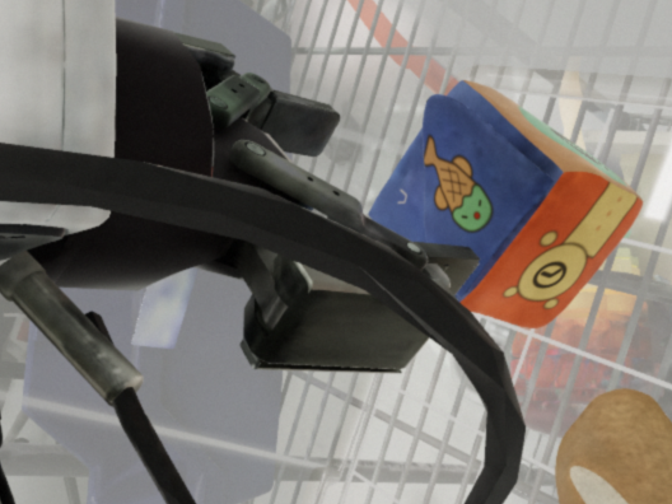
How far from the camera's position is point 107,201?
0.07m

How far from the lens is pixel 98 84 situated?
112 millimetres

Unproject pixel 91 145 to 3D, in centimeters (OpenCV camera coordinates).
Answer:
(-3.6, -1.6, 11.1)

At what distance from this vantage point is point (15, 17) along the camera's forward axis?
4.13 inches

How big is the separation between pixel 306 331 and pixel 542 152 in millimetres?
165

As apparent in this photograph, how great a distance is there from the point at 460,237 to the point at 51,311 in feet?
0.70

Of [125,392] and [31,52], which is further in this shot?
[125,392]

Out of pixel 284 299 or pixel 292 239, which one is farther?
pixel 284 299

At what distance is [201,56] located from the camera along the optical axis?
0.28 m

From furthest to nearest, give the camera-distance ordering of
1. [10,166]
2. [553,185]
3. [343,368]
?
[553,185], [343,368], [10,166]

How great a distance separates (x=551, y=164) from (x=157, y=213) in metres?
0.26

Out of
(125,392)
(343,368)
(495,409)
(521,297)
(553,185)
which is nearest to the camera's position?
(495,409)

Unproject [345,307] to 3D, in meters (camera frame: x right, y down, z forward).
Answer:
(0.002, 0.014, 0.193)

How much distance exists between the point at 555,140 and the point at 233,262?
0.585ft

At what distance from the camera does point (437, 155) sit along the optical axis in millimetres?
335

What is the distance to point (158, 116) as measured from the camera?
0.591 ft

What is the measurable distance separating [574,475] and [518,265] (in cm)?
9.0

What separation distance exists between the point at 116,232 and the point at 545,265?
0.711ft

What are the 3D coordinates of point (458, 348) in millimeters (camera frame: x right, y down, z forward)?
(15, 12, 92)

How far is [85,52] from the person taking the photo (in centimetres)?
11.1

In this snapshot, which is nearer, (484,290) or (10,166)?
(10,166)

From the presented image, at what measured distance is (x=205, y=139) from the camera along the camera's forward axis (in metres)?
0.19

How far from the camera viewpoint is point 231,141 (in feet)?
0.77
